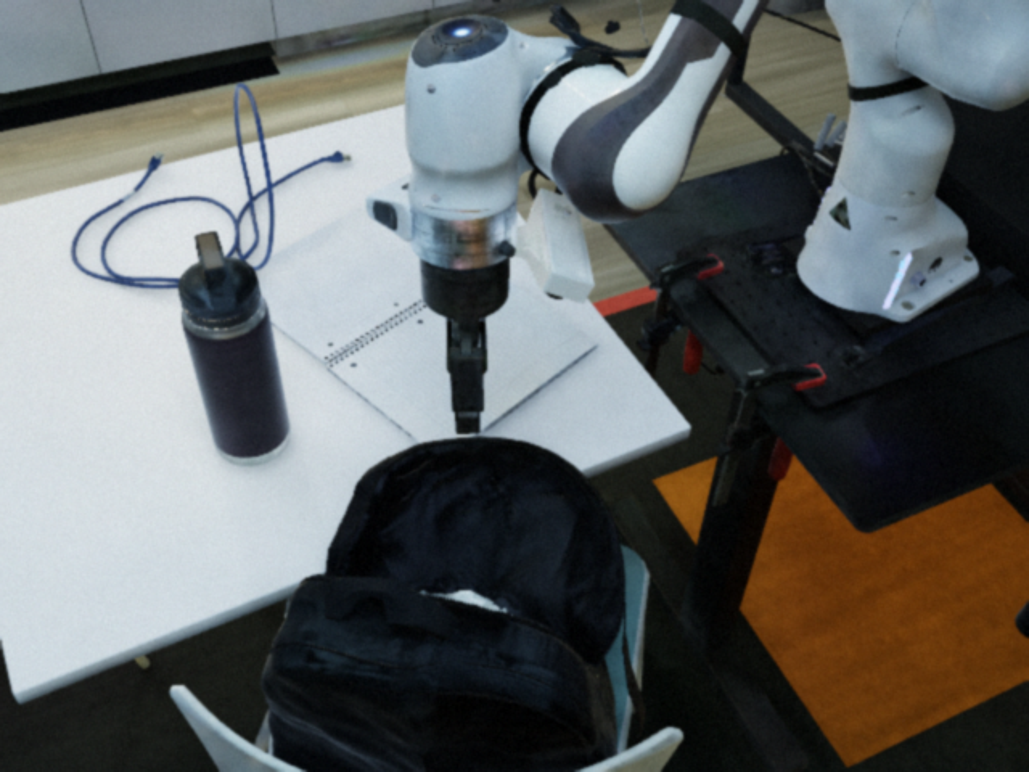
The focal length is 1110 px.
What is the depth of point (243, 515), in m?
1.181
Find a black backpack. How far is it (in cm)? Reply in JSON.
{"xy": [436, 674], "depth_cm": 86.5}
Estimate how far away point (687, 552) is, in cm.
202.7
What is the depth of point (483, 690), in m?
0.872
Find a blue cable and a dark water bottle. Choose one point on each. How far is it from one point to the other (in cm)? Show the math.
Blue cable: pixel (156, 156), depth ≈ 157.5 cm
Dark water bottle: pixel (250, 354), depth ≈ 110.6 cm
Gap in the image plane ≈ 38.3 cm
Depth gap = 157.5 − 110.6 = 46.9 cm
Straight-line distance = √(gap in the image plane² + depth gap²) = √(38.3² + 46.9²) = 60.6 cm
